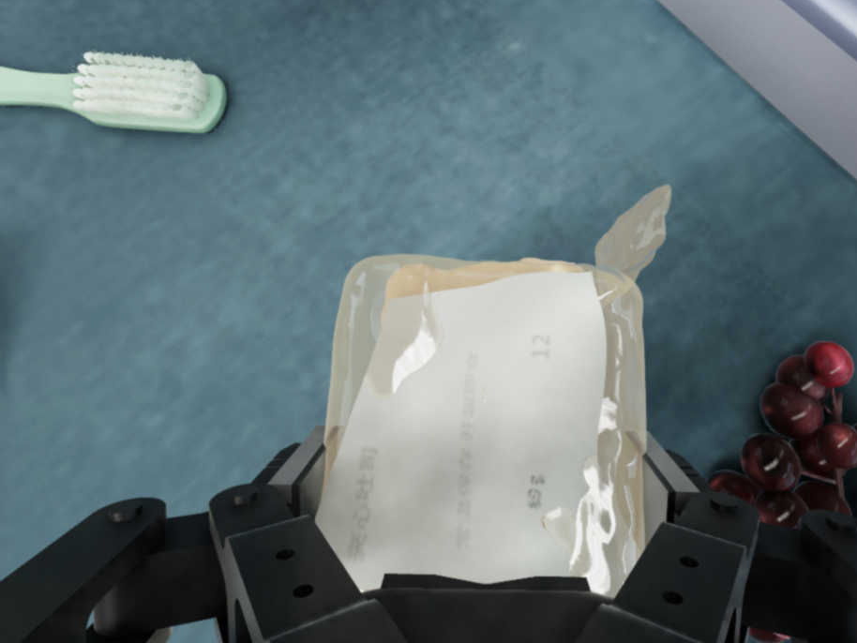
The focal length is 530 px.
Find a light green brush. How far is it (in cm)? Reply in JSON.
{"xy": [122, 92], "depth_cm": 26.6}
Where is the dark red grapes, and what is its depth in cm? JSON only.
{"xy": [802, 383], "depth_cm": 21.9}
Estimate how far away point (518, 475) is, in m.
0.12
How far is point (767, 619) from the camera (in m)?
0.10
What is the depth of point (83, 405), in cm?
25.3
